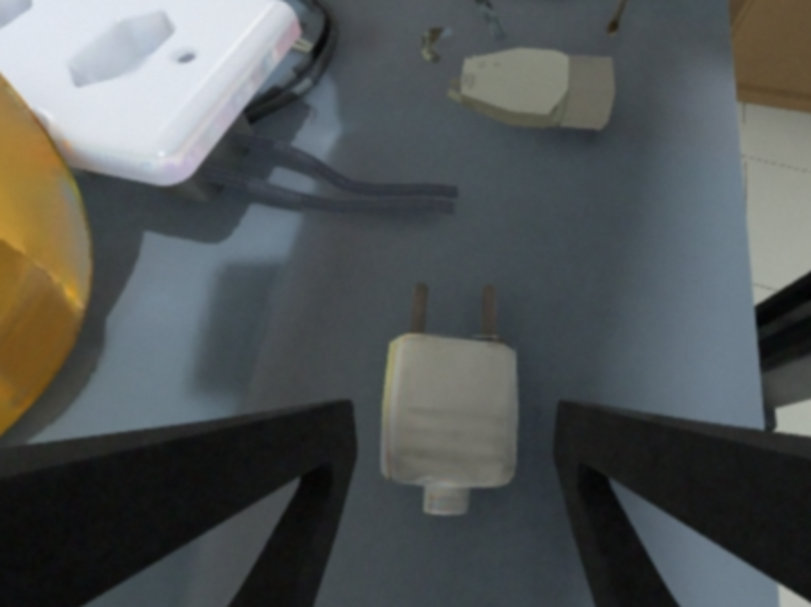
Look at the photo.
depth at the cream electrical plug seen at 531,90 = 12.4 centimeters.
